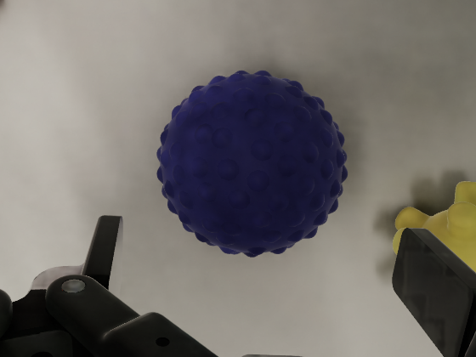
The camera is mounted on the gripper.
[request] How wide is the purple ball at column 276, row 139, for grasping purposes?
[reply] 3 inches
[request] Give me the depth of the purple ball at column 276, row 139.
[reply] 8 inches
